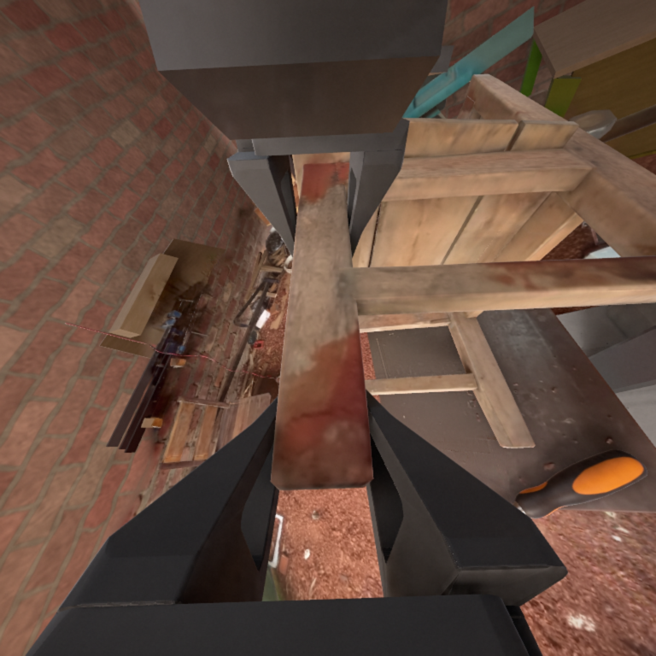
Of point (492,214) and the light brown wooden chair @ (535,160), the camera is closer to the light brown wooden chair @ (535,160).
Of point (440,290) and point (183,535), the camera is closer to point (183,535).
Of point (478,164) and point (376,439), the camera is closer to point (376,439).
